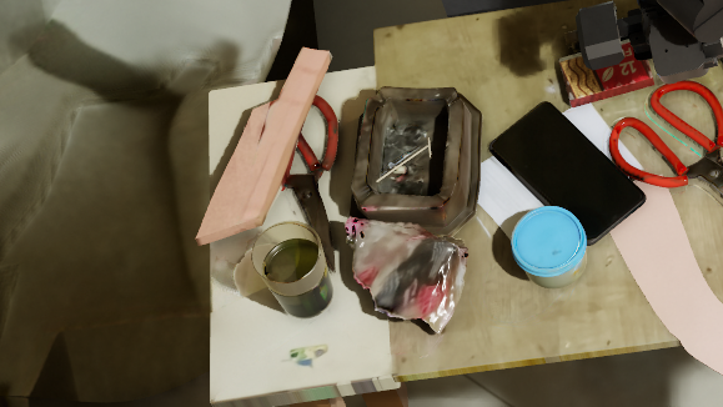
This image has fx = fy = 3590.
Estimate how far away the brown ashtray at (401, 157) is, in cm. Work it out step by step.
Actual size ~ 12.7 cm
Endpoints: (354, 152), (480, 166)
Size in the image = sqrt((480 - 354)**2 + (166 - 152)**2) = 127 px
Distance from the camera = focal length * actual size / size in the image = 3590 * 12.7 / 127 = 359.0 cm
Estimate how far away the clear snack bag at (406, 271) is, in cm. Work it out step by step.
Actual size ~ 11.7 cm
Endpoints: (353, 253), (461, 290)
Size in the image = sqrt((461 - 353)**2 + (290 - 253)**2) = 114 px
Distance from the camera = focal length * actual size / size in the image = 3590 * 11.7 / 114 = 368.4 cm
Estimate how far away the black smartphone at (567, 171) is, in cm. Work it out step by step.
Actual size ~ 8.1 cm
Endpoints: (539, 201), (594, 144)
Size in the image = sqrt((594 - 539)**2 + (201 - 144)**2) = 79 px
Distance from the camera = focal length * actual size / size in the image = 3590 * 8.1 / 79 = 368.1 cm
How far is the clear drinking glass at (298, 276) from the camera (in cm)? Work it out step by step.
Actual size ~ 10.5 cm
Endpoints: (272, 224), (318, 315)
Size in the image = sqrt((318 - 272)**2 + (315 - 224)**2) = 102 px
Distance from the camera = focal length * actual size / size in the image = 3590 * 10.5 / 102 = 369.6 cm
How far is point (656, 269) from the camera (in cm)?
349.4
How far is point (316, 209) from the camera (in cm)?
359.4
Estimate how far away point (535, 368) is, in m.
4.154
